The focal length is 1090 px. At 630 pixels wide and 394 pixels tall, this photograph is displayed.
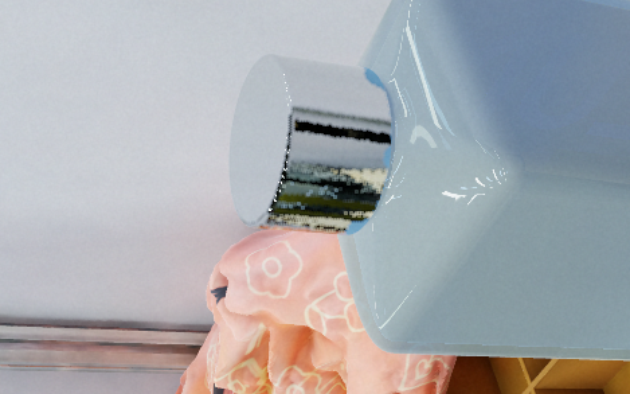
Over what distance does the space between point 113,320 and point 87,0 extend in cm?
50.7

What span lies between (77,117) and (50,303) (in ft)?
1.111

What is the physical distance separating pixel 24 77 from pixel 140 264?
0.292m

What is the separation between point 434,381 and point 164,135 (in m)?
0.206

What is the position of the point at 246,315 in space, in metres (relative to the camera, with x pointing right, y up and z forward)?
(-0.039, -0.067, 0.620)

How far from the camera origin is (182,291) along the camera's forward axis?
0.865 meters

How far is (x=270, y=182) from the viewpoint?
19.5 centimetres

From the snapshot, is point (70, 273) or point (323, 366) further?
point (70, 273)

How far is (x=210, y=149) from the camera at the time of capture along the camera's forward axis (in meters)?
0.617

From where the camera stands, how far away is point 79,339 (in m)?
0.904

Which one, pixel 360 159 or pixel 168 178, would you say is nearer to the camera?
pixel 360 159

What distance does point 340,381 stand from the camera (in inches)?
26.03

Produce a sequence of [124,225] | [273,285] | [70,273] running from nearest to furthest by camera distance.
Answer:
[273,285] → [124,225] → [70,273]

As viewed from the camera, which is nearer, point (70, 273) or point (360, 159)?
point (360, 159)

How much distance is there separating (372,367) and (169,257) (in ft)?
0.758

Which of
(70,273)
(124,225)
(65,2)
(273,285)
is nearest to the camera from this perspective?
(65,2)

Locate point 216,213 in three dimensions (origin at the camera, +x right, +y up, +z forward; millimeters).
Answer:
(-64, -10, 710)

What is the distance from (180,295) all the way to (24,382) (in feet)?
0.499

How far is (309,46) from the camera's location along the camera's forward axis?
51.4 centimetres

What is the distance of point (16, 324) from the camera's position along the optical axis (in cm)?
91.8

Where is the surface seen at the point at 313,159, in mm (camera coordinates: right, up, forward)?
(0, 7, 191)

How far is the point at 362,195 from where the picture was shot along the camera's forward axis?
197 mm

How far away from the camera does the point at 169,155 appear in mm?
621
